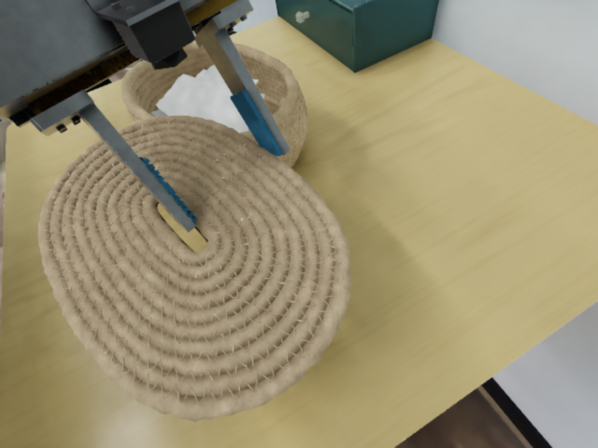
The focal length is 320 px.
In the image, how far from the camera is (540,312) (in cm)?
24.7

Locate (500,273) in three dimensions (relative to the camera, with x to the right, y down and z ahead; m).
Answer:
(0.168, 0.042, 0.268)

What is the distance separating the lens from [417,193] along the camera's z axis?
0.325 metres

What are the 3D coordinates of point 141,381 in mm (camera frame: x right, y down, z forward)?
(-75, 75, 154)

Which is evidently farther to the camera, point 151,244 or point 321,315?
point 151,244

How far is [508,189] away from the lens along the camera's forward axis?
1.027ft

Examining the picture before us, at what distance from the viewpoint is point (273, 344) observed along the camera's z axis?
154mm

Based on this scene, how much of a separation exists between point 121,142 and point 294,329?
129 millimetres

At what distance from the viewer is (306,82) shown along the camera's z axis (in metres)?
0.460

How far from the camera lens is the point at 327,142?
38.5 cm

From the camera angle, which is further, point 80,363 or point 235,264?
point 80,363

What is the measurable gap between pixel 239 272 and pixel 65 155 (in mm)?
404

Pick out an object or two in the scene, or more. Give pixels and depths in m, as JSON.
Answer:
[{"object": "beige woven basket lid", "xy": [193, 315], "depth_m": 0.167}]

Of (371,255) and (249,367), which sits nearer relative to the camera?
(249,367)

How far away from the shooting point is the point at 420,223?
0.305m

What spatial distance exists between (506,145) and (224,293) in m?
0.337

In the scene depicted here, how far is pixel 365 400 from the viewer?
0.230 metres

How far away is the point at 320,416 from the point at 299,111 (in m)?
0.268
